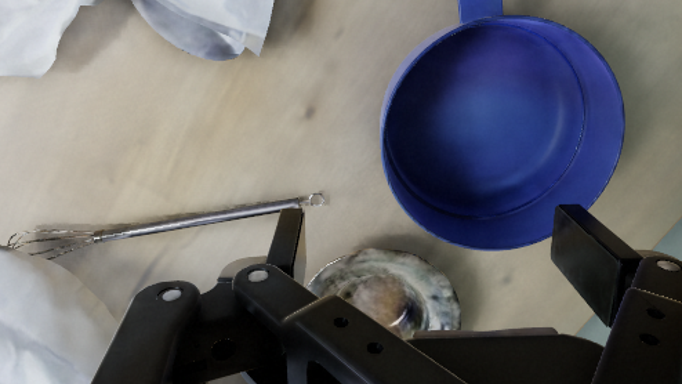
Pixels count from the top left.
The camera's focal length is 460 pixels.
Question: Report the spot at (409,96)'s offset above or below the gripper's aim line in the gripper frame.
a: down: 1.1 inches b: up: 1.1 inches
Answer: b: up: 1.1 inches

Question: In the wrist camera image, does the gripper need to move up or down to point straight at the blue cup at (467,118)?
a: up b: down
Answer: a: up

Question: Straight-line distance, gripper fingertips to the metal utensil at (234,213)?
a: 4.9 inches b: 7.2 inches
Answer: a: 4.9 inches

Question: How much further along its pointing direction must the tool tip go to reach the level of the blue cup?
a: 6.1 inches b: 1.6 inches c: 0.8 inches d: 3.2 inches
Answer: d: 3.2 inches

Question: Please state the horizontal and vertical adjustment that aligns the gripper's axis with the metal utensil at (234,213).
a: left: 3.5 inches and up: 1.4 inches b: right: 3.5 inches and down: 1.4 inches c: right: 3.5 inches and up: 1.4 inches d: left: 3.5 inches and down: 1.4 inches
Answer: d: left: 3.5 inches and down: 1.4 inches

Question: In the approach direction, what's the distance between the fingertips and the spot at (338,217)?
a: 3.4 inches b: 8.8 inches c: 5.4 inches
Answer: a: 3.4 inches

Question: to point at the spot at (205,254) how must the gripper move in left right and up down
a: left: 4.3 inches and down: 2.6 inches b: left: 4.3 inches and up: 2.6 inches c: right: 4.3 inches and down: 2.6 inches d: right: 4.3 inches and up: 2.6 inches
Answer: a: left: 4.3 inches and down: 2.6 inches

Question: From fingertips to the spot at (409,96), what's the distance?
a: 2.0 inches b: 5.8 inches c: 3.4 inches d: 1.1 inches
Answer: c: 3.4 inches

